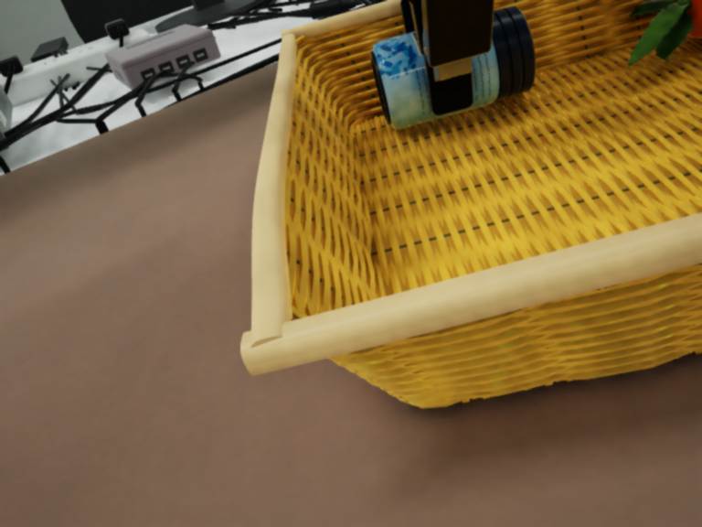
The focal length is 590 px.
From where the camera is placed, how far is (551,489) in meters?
0.142

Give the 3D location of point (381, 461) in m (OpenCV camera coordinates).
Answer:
(0.008, 0.054, 0.161)

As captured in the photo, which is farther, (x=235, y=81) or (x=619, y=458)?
(x=235, y=81)

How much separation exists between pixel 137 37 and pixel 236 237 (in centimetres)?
63.1

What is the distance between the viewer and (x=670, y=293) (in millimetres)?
128

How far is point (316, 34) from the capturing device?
34.9 cm

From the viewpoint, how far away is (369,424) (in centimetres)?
17.2

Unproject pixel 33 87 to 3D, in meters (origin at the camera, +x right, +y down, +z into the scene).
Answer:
(-0.414, -0.229, 0.771)

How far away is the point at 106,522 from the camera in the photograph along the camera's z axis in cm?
16.7

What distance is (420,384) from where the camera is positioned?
0.152 metres

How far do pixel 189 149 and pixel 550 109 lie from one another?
0.244 m

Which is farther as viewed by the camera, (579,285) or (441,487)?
(441,487)

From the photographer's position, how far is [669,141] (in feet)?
0.830

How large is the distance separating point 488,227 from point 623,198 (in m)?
0.051

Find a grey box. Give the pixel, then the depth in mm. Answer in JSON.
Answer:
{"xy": [186, 53], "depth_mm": 606}

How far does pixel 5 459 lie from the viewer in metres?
0.200

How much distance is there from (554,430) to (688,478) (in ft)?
0.103

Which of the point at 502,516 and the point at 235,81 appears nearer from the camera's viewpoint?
the point at 502,516
